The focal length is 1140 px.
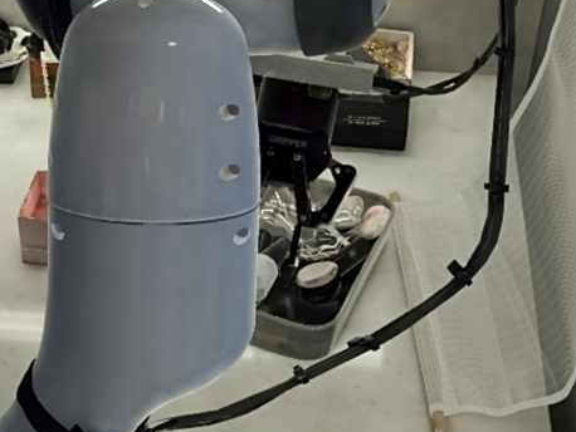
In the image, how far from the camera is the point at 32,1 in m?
0.616

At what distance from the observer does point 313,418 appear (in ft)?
3.486

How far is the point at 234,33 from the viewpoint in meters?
0.560

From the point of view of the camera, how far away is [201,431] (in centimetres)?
104.5

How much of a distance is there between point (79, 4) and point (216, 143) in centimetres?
11.7

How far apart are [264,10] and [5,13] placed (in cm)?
97.7

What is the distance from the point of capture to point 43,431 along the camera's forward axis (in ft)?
1.894

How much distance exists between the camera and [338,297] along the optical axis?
1.167 meters

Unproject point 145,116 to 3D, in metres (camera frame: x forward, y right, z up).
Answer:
(0.534, -0.067, 0.047)

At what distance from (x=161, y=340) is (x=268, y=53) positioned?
17.9 cm

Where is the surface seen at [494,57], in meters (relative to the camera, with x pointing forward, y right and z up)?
(1.495, 0.265, 0.204)

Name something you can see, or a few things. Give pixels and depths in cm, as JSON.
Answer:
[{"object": "grey bin", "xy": [307, 339], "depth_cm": 109.8}]

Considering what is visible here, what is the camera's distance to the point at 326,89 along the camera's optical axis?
100.9cm

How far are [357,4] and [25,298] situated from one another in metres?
0.676

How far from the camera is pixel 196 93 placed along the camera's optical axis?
539 millimetres
